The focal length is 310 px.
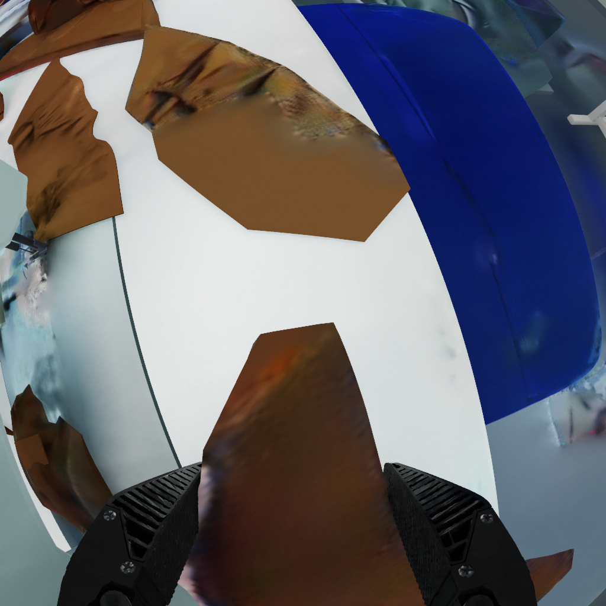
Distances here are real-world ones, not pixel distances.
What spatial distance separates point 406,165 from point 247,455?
0.334m

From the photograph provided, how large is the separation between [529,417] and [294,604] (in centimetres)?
44.4

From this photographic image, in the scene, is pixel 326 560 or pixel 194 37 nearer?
pixel 326 560

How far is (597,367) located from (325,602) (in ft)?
2.091

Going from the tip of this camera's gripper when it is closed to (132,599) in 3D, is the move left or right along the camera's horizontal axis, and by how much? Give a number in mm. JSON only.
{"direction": "left", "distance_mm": 44}

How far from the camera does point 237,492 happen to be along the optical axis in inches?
4.12

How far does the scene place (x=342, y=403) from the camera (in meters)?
0.116

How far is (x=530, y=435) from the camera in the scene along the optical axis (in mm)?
375

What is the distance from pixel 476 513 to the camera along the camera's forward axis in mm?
77

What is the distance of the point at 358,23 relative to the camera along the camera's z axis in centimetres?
35.0

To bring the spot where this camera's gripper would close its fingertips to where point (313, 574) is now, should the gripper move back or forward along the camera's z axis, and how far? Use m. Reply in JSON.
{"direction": "back", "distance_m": 0.033}

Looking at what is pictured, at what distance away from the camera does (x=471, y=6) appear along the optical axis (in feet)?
2.122

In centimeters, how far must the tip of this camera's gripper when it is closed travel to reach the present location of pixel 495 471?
41.8

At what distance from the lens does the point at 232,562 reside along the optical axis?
0.099m

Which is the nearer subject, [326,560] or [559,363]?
[326,560]

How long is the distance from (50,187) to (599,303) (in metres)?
0.920

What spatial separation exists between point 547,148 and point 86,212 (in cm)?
58.5

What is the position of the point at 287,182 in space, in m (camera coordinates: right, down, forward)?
(-0.011, -0.086, 0.212)

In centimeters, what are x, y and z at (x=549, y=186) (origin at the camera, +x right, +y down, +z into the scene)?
(34.4, -16.3, 31.9)

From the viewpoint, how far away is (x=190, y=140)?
0.217 m

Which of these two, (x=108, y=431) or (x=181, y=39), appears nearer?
(x=108, y=431)

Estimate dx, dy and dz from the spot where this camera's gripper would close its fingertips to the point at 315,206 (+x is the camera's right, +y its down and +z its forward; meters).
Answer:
(0.011, -0.144, 0.073)

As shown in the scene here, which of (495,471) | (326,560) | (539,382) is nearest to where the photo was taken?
(326,560)

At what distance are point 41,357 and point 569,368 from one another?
587 millimetres

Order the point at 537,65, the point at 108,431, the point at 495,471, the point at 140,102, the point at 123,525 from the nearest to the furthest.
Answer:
the point at 123,525 < the point at 108,431 < the point at 140,102 < the point at 495,471 < the point at 537,65

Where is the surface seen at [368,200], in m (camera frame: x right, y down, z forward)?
(0.047, -0.073, 0.213)

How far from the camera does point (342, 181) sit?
8.35 inches
